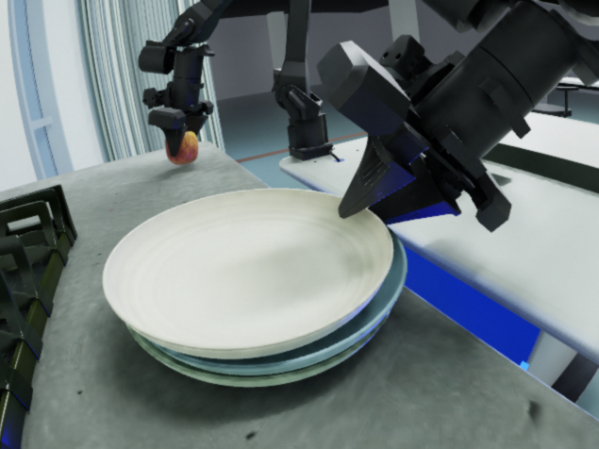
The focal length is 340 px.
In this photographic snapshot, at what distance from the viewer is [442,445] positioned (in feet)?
0.444

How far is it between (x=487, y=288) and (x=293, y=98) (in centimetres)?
42.6

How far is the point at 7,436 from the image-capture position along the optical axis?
11.7 centimetres

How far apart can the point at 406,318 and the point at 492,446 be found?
11.3 cm

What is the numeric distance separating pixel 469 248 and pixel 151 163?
0.709 metres

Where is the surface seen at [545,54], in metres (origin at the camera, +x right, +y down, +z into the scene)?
(0.145, -0.092, 0.141)

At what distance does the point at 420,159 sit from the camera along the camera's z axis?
0.811 feet

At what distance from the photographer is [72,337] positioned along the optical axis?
0.739 ft

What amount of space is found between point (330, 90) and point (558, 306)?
0.732 feet

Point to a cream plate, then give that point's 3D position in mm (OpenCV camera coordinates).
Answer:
(184,260), at (-89, 30, 252)

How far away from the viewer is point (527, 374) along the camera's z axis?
0.158 metres

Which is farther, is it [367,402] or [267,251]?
[267,251]

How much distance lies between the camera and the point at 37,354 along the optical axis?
19.5 centimetres

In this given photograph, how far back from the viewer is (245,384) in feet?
0.514

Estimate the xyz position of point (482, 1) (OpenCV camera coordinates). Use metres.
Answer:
(0.118, -0.134, 0.157)

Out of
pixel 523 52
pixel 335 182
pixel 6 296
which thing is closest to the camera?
pixel 523 52

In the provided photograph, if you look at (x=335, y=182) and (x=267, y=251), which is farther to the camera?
(x=335, y=182)

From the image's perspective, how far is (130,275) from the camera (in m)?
0.222
